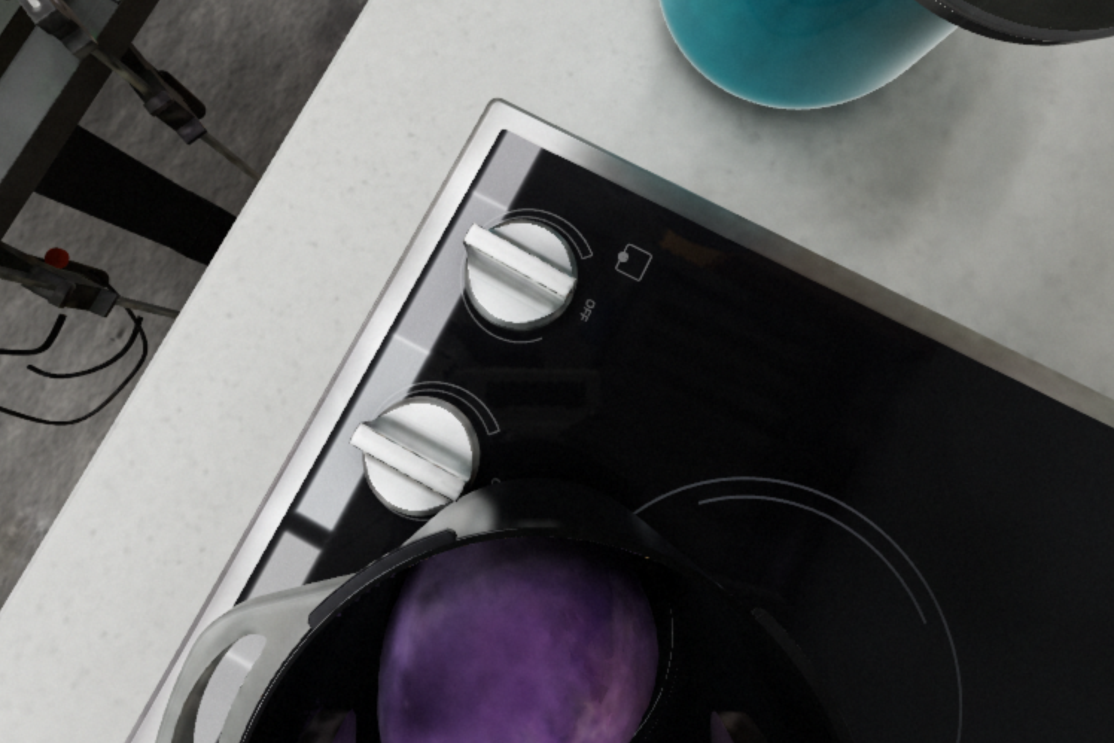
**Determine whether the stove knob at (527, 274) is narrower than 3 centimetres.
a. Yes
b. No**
b

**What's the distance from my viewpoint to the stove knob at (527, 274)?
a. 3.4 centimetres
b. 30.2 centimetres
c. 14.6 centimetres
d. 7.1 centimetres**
c

